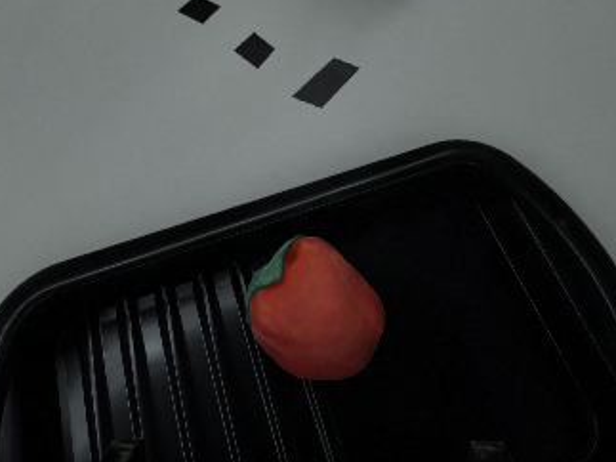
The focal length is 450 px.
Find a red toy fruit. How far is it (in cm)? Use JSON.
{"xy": [294, 291], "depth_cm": 15.6}
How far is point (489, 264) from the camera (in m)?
0.211
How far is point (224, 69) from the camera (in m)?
0.263
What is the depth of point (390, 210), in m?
0.222
